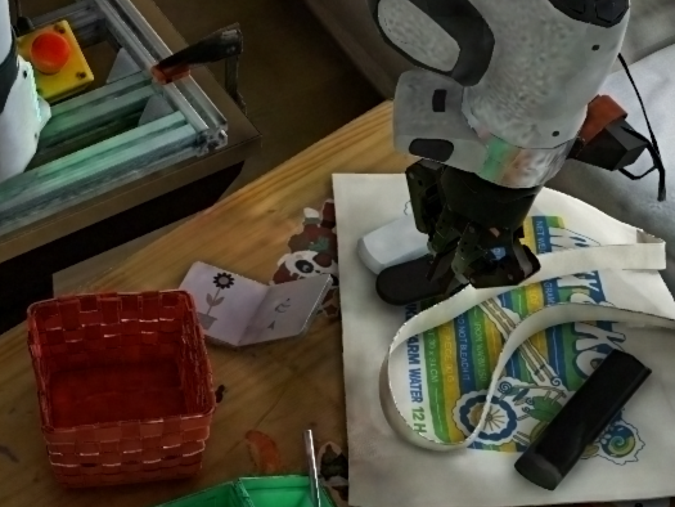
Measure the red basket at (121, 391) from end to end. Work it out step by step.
True size ≈ 15.2 cm
Edge pixels: (111, 290), (135, 482)
Size in the image = sqrt((135 - 111)^2 + (482 - 290)^2) = 193 px
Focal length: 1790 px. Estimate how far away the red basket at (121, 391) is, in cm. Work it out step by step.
Depth = focal length * true size / size in the image = 1790 * 15.2 / 193 = 141.0 cm
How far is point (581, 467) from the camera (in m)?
1.422
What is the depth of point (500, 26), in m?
1.186
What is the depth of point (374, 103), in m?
3.028
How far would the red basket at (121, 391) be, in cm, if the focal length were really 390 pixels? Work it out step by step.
Depth = focal length * true size / size in the image = 390 * 15.2 / 193 = 30.7 cm
